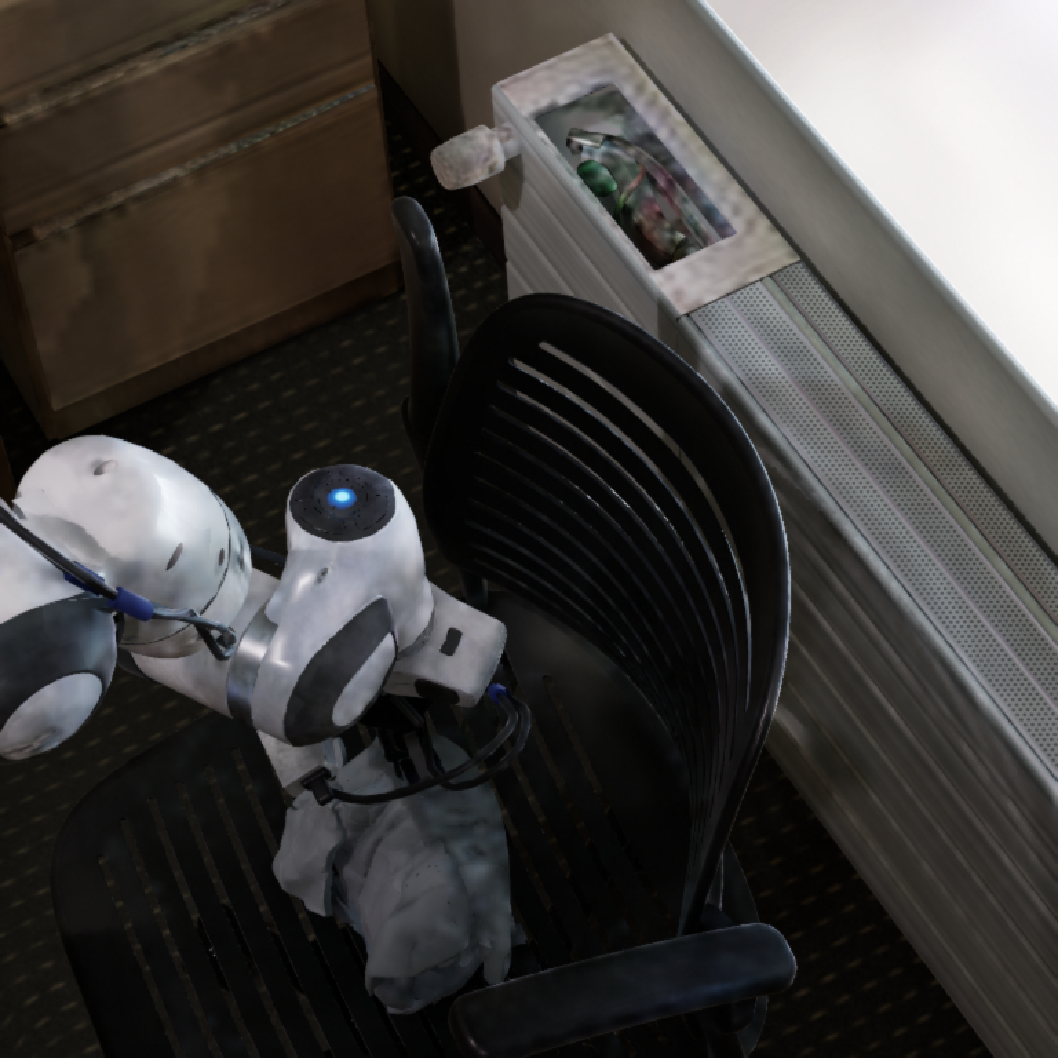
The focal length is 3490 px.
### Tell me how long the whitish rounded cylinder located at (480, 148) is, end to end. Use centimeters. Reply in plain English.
It's 8 centimetres long.

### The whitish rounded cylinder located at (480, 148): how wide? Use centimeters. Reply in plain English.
Just about 4 centimetres.

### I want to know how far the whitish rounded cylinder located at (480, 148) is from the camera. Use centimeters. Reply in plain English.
295 centimetres.

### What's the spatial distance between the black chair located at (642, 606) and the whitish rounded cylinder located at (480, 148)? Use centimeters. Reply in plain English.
Best guess: 58 centimetres.

